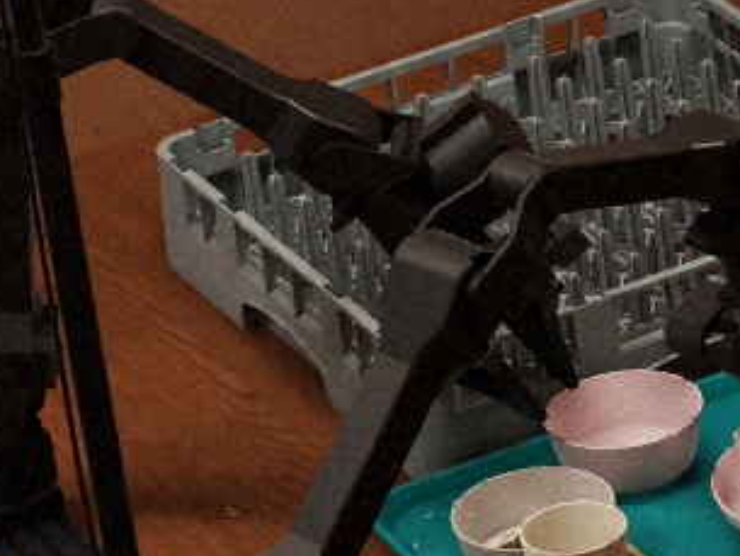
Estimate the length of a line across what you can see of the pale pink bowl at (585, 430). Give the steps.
Physical size ≈ 11.8 cm
Edges: (545, 430), (698, 430)
Size in pixels = 698 − 545 = 153 px
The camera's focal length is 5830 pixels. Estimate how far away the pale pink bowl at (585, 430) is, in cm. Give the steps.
Depth = focal length × physical size ÷ size in pixels = 5830 × 11.8 ÷ 153 = 449.6 cm
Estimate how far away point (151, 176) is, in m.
4.885
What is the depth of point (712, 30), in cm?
482.5
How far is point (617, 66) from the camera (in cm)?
473.9
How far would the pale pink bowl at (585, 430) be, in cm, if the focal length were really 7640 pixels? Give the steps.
Depth = focal length × physical size ÷ size in pixels = 7640 × 11.8 ÷ 153 = 589.2 cm
